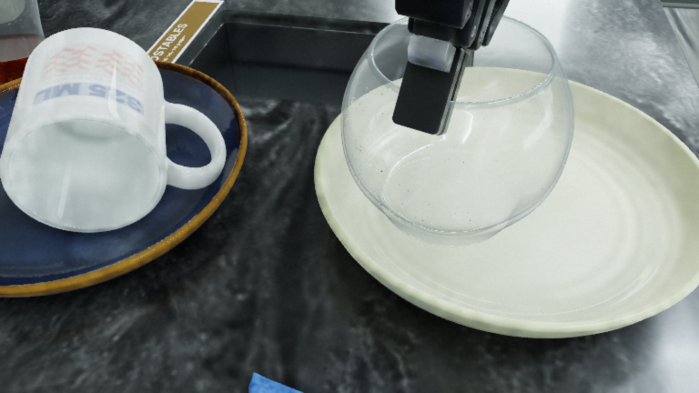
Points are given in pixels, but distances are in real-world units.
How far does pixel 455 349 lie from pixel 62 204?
0.234 m

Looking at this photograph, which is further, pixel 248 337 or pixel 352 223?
pixel 352 223

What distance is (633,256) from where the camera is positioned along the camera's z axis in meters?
0.320

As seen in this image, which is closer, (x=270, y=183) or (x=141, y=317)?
(x=141, y=317)

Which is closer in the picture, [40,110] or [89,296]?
[40,110]

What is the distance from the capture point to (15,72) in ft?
1.452

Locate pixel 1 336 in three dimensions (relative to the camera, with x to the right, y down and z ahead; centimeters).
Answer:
(-17.7, 7.1, 29.4)

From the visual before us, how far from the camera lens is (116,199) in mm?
346

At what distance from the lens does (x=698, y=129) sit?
420mm

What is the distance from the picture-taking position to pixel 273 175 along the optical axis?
386 millimetres

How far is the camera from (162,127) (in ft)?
1.092

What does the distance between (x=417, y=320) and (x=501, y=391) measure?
0.176ft

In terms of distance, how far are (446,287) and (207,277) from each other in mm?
132

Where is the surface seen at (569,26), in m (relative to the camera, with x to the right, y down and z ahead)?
(0.207, -0.160, 0.543)

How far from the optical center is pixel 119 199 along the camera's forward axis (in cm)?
34.6

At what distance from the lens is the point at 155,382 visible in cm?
27.4

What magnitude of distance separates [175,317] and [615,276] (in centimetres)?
23.5
